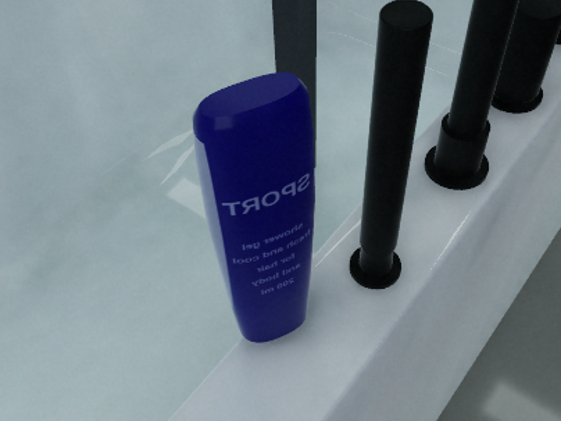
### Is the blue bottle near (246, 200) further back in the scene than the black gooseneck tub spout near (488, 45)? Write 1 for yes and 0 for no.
0

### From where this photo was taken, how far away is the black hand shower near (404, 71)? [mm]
300 millimetres

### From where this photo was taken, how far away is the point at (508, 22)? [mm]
387 millimetres

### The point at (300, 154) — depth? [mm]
297 millimetres

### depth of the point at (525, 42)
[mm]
484 millimetres

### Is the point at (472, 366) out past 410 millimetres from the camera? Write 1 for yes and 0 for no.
1

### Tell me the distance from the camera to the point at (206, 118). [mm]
269 millimetres

